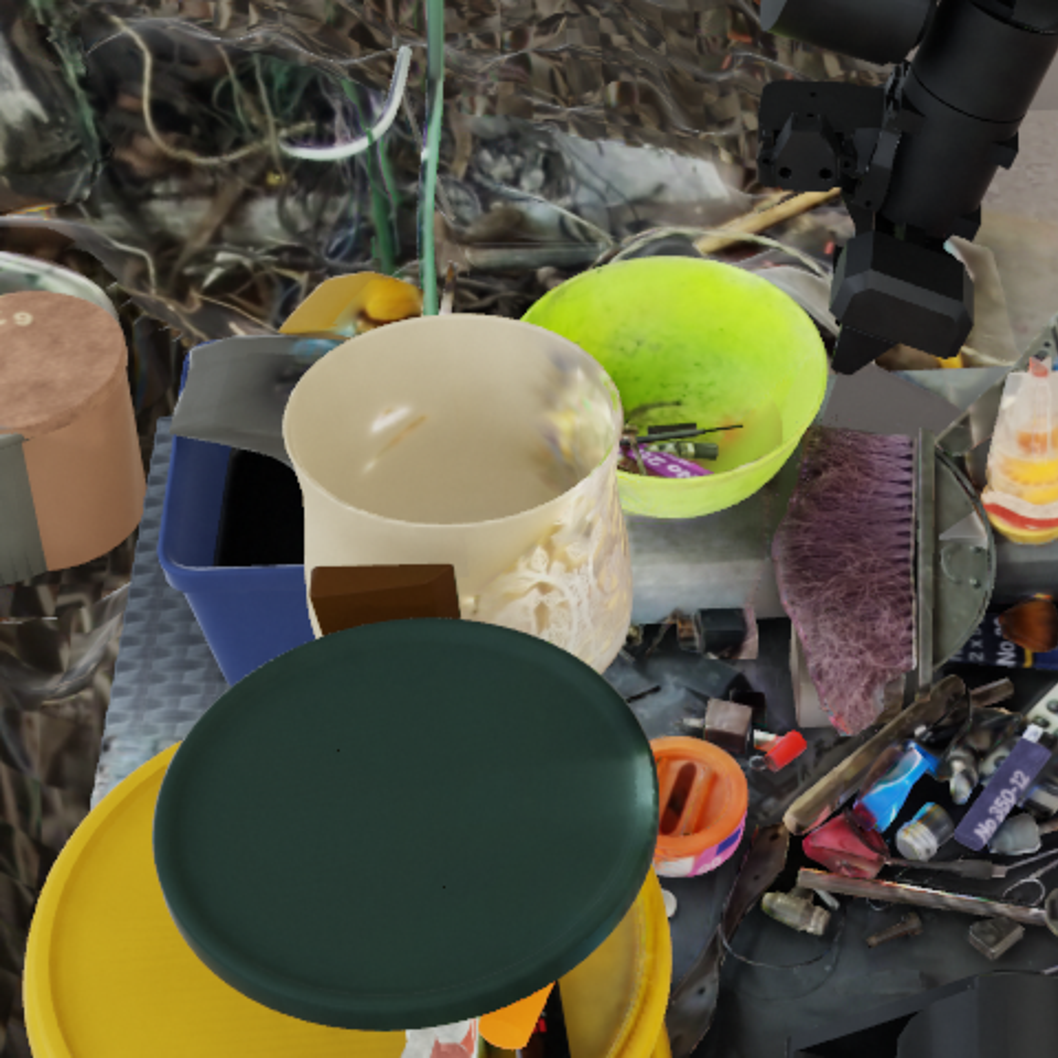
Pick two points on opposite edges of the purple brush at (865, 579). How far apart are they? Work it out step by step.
Actual size ≈ 7.4 cm
Endpoints: (775, 579), (914, 579)
Apparent size = 914 − 775 = 139 px
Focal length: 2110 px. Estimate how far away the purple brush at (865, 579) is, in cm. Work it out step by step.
Distance from the camera = focal length × actual size / apparent size = 2110 × 7.4 / 139 = 112.3 cm
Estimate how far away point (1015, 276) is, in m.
2.553
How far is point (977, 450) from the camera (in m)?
1.198
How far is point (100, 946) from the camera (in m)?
0.787
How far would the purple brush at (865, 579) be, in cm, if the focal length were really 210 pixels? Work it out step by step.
Distance from the camera = focal length × actual size / apparent size = 210 × 7.4 / 139 = 11.2 cm
